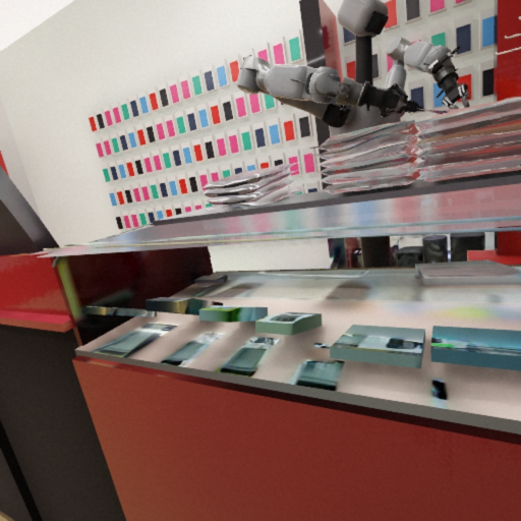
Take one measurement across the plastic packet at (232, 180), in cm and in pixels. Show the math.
Physical span ~ 23.7 cm
Edges: (201, 187), (288, 168)
Span in the image = sqrt((288 - 201)**2 + (187 - 168)**2) = 89 px
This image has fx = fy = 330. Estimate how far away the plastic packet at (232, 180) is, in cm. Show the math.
Depth = focal length * physical span / span in the image = 330 * 23.7 / 89 = 87.9 cm
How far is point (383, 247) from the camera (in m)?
1.482
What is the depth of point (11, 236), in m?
0.772
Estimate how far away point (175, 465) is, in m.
0.589
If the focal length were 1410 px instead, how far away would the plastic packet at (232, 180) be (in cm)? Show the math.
Depth = focal length * physical span / span in the image = 1410 * 23.7 / 89 = 375.5 cm
